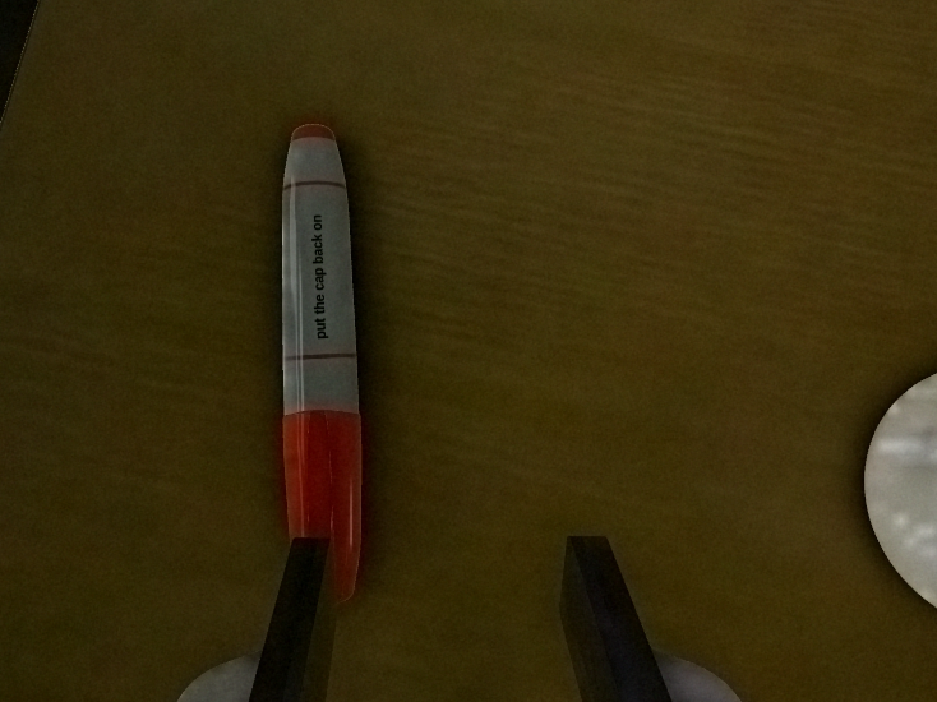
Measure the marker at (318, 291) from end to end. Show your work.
Real size ≈ 8.5 cm
Edge pixels: (316, 123), (321, 409)
Size in the image = sqrt((321 - 316)^2 + (409 - 123)^2) = 286 px
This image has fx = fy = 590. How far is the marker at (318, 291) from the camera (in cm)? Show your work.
Distance from the camera = focal length * real size / size in the image = 590 * 8.5 / 286 = 17.5 cm
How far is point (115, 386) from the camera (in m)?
0.182
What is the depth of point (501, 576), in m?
0.175
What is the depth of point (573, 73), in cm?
19.1
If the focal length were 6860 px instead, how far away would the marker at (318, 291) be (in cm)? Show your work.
Distance from the camera = focal length * real size / size in the image = 6860 * 8.5 / 286 = 203.9 cm
